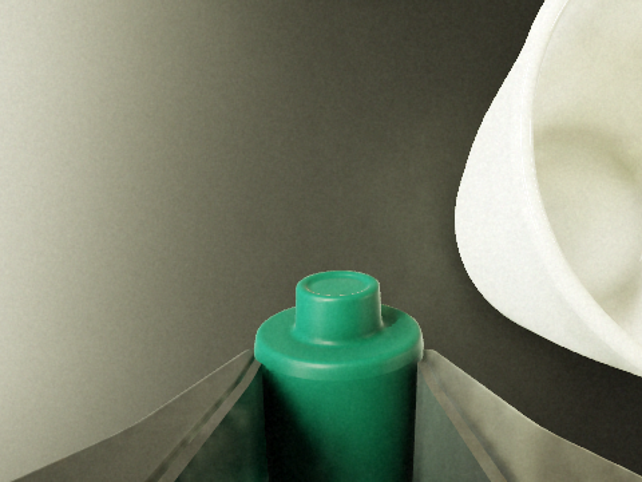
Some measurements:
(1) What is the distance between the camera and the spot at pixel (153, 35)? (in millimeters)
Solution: approx. 235 millimeters
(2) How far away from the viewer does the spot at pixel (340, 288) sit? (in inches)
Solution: approx. 3.8 inches
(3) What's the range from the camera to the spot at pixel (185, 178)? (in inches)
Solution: approx. 9.1 inches
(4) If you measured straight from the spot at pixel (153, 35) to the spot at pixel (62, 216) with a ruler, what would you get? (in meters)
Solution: approx. 0.055 meters
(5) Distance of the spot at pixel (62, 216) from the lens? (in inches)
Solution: approx. 9.0 inches
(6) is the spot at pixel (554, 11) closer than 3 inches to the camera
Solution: no
